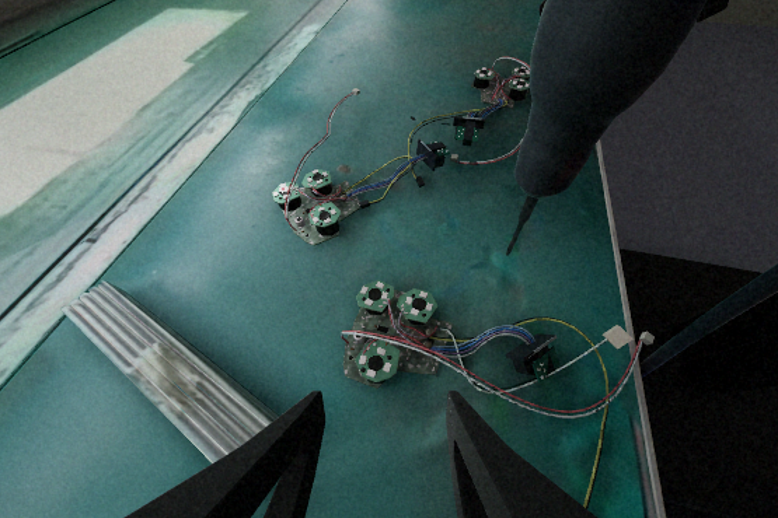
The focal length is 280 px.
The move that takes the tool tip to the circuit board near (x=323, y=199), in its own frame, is 51mm left, 57mm up and 133mm forward.
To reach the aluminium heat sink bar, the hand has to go left.
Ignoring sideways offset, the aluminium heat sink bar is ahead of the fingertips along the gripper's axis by 32mm.
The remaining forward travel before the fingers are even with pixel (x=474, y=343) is 51mm.
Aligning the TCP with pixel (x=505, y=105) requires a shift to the right.
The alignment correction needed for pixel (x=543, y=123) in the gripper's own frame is 46mm right and 86mm up.
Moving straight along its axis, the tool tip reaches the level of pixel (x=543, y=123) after 19mm.
